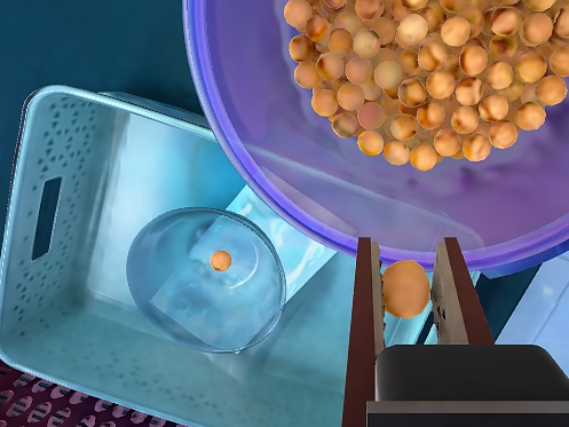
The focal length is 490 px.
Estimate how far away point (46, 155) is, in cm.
34.3
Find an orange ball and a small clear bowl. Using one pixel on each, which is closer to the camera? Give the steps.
Orange ball: pixel (400, 279), depth ≈ 14.1 cm
Small clear bowl: pixel (168, 303), depth ≈ 39.9 cm
Depths: 14.1 < 39.9
Closer: orange ball
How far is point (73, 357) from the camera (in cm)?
39.3
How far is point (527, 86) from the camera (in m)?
0.296
